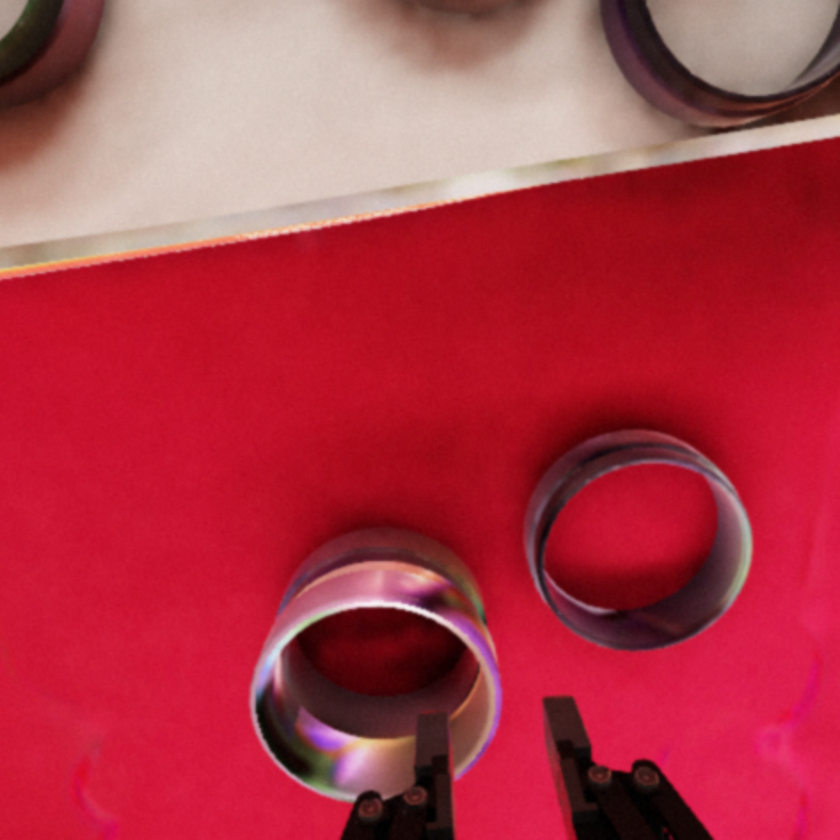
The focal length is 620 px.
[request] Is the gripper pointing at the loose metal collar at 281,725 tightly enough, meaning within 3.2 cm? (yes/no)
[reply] No
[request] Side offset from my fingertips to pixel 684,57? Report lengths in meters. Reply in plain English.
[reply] Centering the tool tip on pixel 684,57 calls for a sideways translation of 0.06 m right.
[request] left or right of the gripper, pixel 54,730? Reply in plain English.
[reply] The lateral correction needed for pixel 54,730 is to the left.
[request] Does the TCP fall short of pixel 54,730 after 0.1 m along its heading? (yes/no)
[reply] No
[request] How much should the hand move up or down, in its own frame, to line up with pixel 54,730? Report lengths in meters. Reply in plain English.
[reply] The gripper's vertical error to pixel 54,730, expressed in its own frame, is 0.05 m down.
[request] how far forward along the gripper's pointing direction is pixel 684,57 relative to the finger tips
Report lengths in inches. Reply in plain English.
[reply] Looking down the gripper's axis, the fingertips are behind pixel 684,57 by 2 in.
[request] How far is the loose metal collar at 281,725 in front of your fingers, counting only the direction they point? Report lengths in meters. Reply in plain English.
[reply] The loose metal collar at 281,725 lies ahead of the gripper tips, along the gripper axis, by 0.02 m.
